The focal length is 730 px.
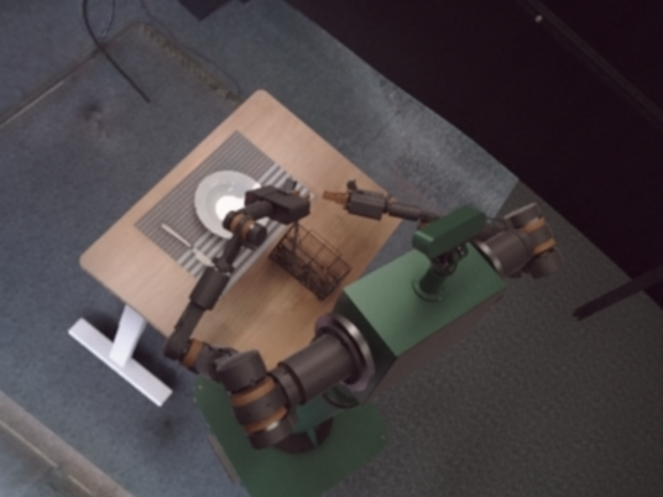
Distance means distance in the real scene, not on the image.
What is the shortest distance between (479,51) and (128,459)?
2055mm

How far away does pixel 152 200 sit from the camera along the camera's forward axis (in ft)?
6.54

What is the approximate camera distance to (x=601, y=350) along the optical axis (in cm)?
312.4

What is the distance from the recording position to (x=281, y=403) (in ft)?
4.35

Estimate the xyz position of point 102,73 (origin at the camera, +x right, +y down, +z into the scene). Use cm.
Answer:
(-87.3, -66.6, 280.9)

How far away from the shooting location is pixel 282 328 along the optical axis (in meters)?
1.98

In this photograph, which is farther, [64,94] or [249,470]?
[64,94]

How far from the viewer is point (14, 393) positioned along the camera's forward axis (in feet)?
7.41

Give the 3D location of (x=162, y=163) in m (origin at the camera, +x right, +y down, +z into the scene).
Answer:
(-0.630, -0.316, 2.746)

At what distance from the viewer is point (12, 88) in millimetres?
2657

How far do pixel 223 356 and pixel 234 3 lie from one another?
7.115ft

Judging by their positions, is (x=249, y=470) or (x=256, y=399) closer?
(x=256, y=399)

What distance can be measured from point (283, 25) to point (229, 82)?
427mm

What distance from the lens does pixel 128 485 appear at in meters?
2.27

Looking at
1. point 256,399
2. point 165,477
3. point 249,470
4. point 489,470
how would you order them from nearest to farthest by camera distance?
point 256,399
point 249,470
point 165,477
point 489,470

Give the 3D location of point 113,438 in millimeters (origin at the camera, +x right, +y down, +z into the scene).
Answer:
(-684, 595, 2304)

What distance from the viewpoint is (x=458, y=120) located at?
3303 millimetres

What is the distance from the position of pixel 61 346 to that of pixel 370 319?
136.3 cm

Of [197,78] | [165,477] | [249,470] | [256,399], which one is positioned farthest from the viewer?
[197,78]

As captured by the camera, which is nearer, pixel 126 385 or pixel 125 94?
pixel 126 385

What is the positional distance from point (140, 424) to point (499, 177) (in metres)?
1.90

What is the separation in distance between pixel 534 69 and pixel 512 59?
9.8cm

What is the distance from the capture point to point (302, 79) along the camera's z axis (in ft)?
10.29
